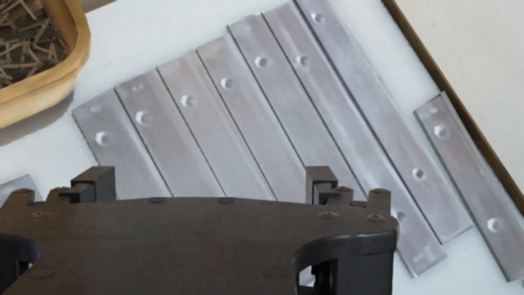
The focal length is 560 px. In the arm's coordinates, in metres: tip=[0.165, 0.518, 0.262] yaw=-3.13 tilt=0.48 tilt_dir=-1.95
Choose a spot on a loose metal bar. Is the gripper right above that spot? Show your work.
Loose metal bar: at (484, 188)
Going straight down, the gripper lands at: (176, 247)
Offset right in the picture: about 0.232 m
Offset up in the picture: about 0.048 m
Picture right, in the arm's axes = (cos(yaw), sin(yaw)) = (cos(-3.13), sin(-3.13)) = (-1.000, -0.012)
Picture up, in the arm's axes = (-sin(yaw), cos(yaw)) = (0.012, -1.000)
Move = offset right * picture right + offset up * picture up = 0.232 * (-1.000, -0.012) + 0.048 * (0.012, -1.000) = (-0.231, -0.051) m
New position = tip + move = (0.165, 0.518) + (-0.231, -0.051) = (-0.066, 0.467) m
Distance to move = sqrt((-0.231)^2 + (-0.051)^2) = 0.237 m
Lined up (within 0.02 m)? 0.237 >= 0.02, so no
